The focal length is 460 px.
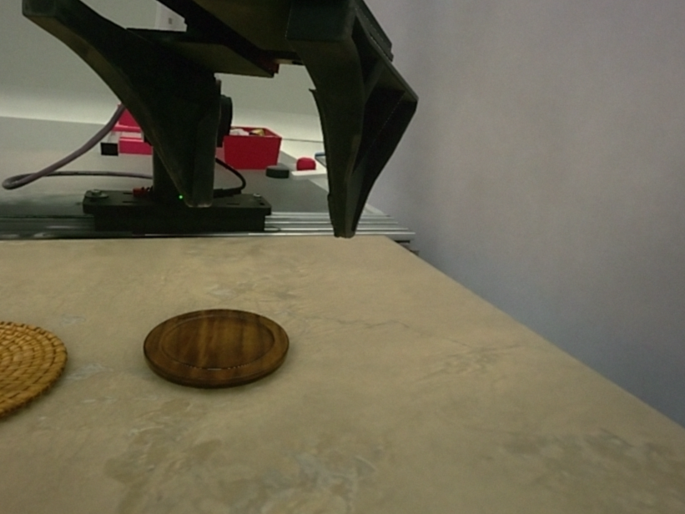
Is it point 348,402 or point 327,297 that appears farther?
point 327,297

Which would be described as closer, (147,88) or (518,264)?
(147,88)

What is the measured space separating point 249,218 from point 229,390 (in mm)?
313

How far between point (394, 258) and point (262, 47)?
345mm

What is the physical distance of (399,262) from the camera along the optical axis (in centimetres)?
51.0

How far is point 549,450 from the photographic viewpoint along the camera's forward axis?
0.799 feet

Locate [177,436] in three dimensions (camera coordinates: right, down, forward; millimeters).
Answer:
(-80, 87, 225)

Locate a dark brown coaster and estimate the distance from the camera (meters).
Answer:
[232, 356], 0.284 meters

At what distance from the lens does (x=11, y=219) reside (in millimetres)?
497

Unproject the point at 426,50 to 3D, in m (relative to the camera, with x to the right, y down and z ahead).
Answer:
(0.109, -0.266, 0.597)

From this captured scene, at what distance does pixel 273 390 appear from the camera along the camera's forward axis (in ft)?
0.880

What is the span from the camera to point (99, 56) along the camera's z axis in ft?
0.674

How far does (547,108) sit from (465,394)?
0.928 feet

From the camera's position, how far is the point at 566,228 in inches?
15.95

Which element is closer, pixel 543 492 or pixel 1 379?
pixel 543 492

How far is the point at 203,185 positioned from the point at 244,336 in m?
0.103

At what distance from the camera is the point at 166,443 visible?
8.68 inches

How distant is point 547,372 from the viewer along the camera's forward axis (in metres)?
0.319
